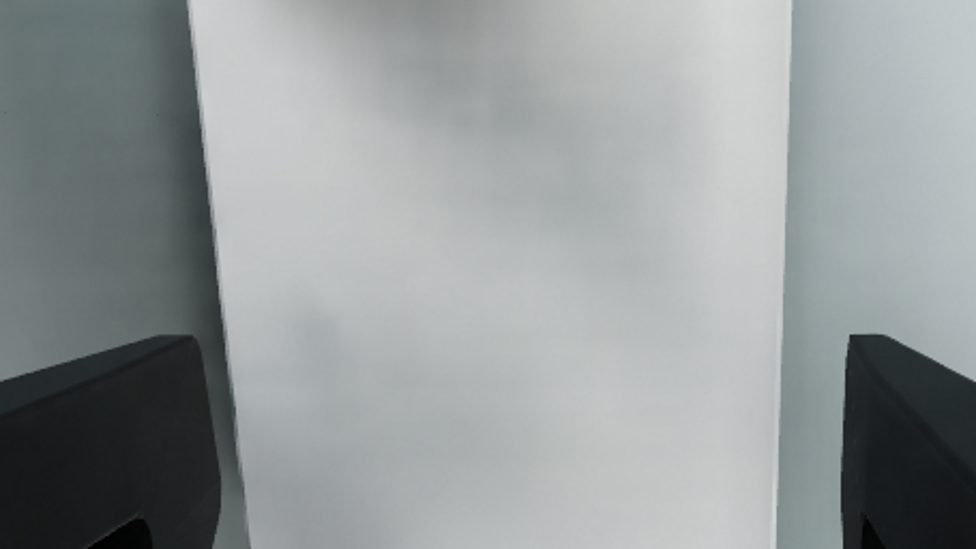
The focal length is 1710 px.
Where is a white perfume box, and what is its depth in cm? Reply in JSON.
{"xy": [485, 232], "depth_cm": 15.3}
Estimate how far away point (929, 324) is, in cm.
19.0
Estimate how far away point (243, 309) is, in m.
0.156
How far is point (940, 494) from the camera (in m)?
0.080
